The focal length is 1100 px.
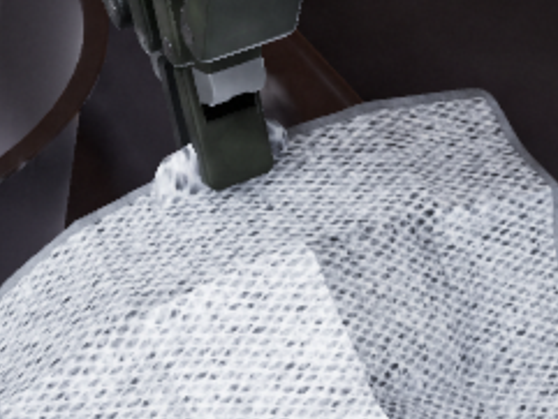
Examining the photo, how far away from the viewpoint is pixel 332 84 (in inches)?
16.17

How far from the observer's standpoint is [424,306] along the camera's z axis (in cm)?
30.5

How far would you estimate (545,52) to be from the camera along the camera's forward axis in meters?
0.432

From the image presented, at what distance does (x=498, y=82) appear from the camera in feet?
1.375

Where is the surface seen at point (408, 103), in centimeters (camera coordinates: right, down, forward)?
(4.0, -3.3, 34.6)

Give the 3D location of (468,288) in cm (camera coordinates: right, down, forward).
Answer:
(5.4, 2.2, 31.9)

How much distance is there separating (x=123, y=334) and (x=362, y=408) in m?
0.063

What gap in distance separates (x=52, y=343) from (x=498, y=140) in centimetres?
15.3

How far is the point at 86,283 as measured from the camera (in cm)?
29.3

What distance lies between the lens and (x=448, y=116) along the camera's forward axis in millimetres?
347

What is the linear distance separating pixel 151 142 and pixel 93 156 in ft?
0.256

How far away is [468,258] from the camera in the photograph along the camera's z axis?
321mm

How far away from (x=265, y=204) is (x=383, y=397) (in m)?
0.064

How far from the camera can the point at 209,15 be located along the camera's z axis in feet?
0.849

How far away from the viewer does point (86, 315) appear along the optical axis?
283 millimetres

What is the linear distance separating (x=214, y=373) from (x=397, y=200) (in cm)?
7.3

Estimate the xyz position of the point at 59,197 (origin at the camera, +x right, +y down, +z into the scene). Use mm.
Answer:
(-98, -5, 485)
